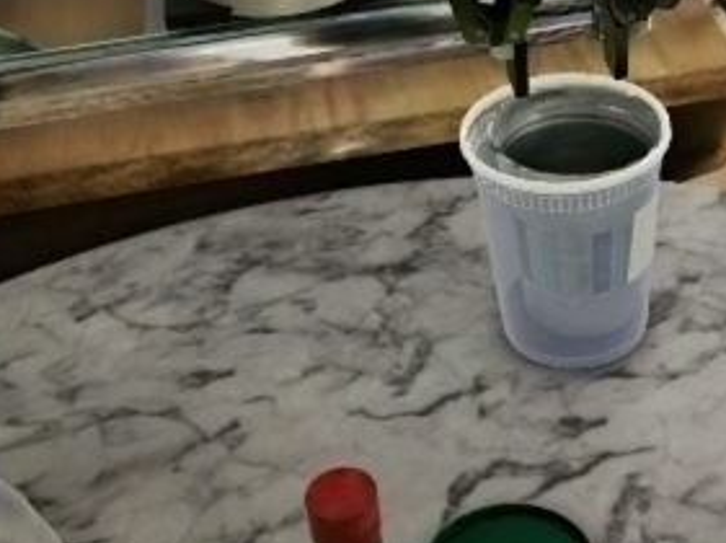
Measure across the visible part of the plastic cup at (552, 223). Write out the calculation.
Real size ≈ 9.9 cm
Opposite edges: (487, 240), (658, 198)
Apparent size = √((658 - 487)² + (240 - 198)²) = 176 px
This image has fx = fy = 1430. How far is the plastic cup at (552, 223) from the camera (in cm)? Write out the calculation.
Distance = focal length × real size / apparent size = 1430 × 9.9 / 176 = 80.4 cm
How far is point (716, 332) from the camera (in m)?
0.85
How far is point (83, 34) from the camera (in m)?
1.09
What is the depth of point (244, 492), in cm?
75.8
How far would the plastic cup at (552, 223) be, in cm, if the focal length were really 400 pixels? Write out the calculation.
Distance = focal length × real size / apparent size = 400 × 9.9 / 176 = 22.5 cm
